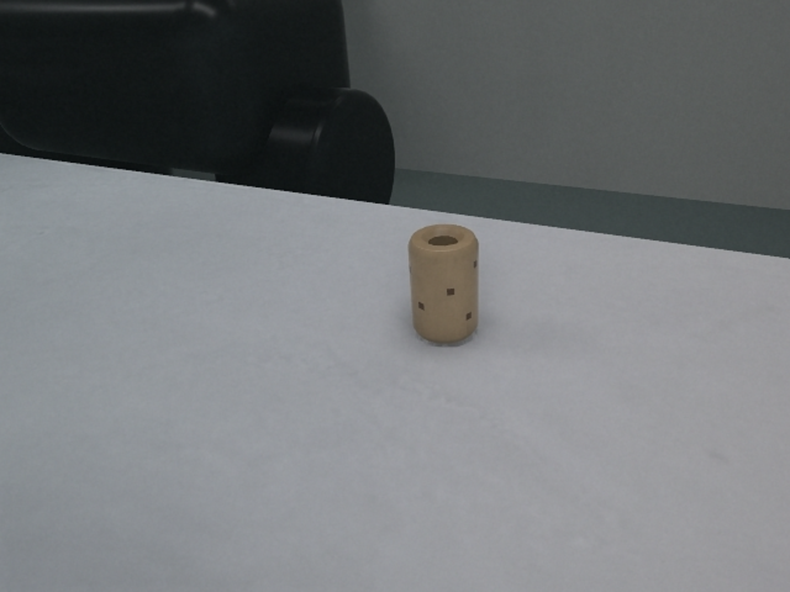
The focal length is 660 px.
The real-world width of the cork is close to 1.7 cm.
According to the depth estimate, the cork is 15.4 cm from the camera.
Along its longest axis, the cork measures 2.9 cm.
